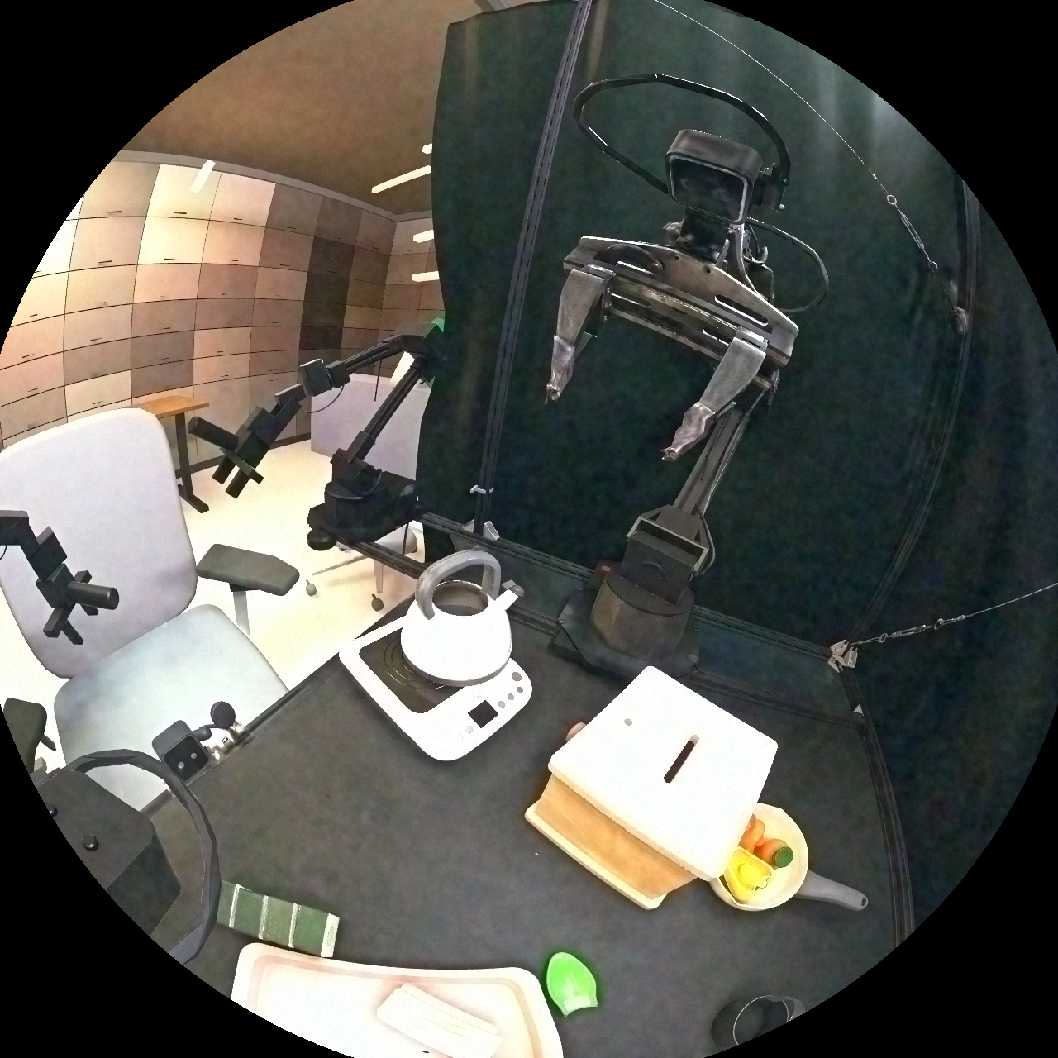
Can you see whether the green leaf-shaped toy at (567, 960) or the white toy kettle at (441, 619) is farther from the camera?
the white toy kettle
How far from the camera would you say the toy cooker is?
324 millimetres
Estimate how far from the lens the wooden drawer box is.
209 millimetres
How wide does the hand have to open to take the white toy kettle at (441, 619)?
110 millimetres
